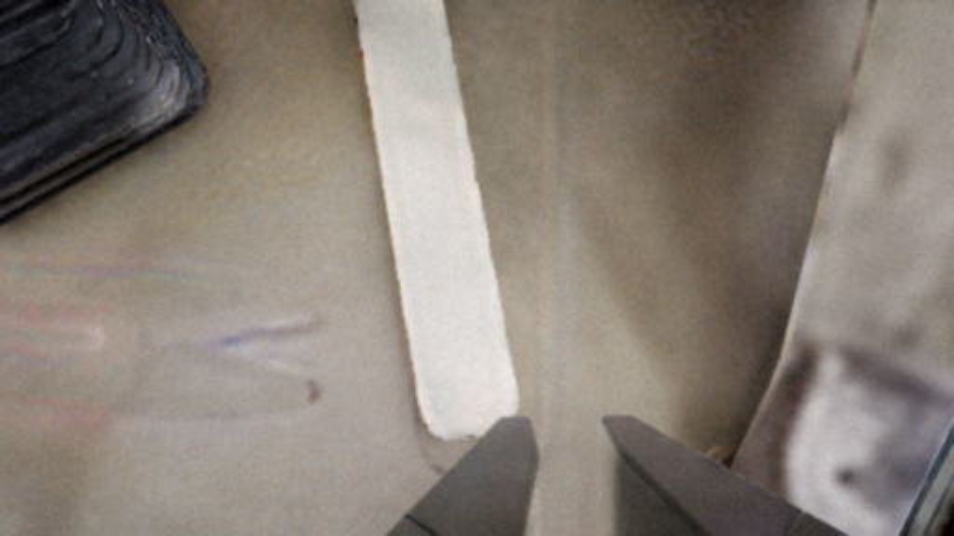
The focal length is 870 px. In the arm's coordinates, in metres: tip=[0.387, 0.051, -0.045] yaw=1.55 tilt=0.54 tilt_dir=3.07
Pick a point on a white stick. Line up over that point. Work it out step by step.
White stick: at (444, 302)
Where the gripper would land: (530, 469)
Offset right in the picture ~ -0.016 m
Offset up in the picture ~ 0.030 m
Picture right, in the arm's axes = (cos(yaw), sin(yaw)) = (cos(1.55), sin(1.55)) = (0.021, 1.000)
Picture up, in the arm's axes = (-sin(yaw), cos(yaw)) = (-1.000, 0.021)
Move = offset right * picture right + offset up * picture up = -0.016 * (0.021, 1.000) + 0.030 * (-1.000, 0.021) = (-0.030, -0.015) m
New position = tip + move = (0.387, 0.051) + (-0.030, -0.015) = (0.357, 0.036) m
Distance to move = sqrt((-0.030)**2 + (-0.015)**2) = 0.034 m
Lined up already (within 0.02 m)? 0.034 >= 0.02, so no
